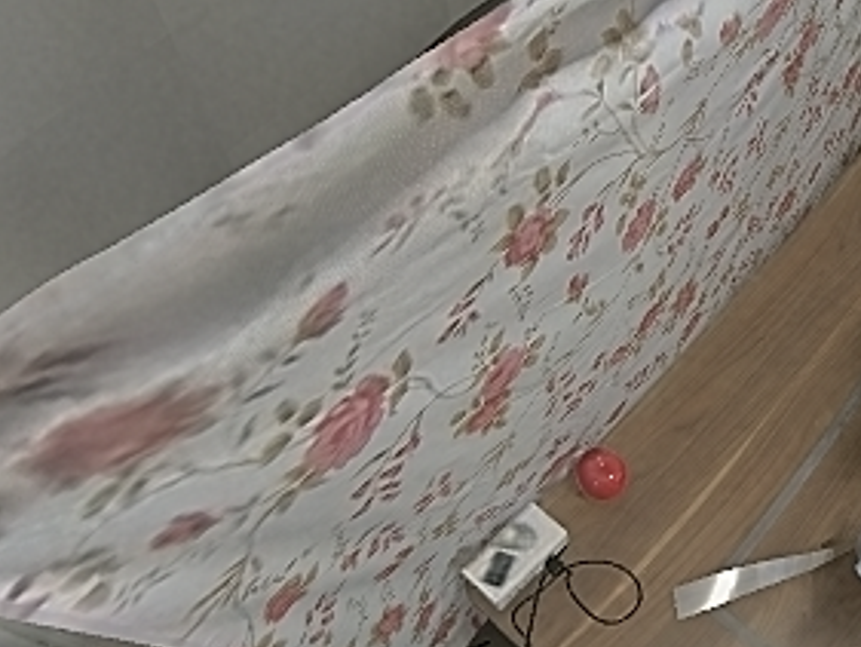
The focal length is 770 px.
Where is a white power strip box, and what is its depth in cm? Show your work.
Position in the image: (497, 581)
Edges: (479, 591), (552, 518)
Size in the image = √((552 - 479)² + (591 - 518)²) = 103 px
Actual size ≈ 14.2 cm
Depth = focal length × actual size / size in the image = 770 × 14.2 / 103 = 106.2 cm
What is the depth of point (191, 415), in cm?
41.1
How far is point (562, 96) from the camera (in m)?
0.527
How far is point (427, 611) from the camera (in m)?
1.021
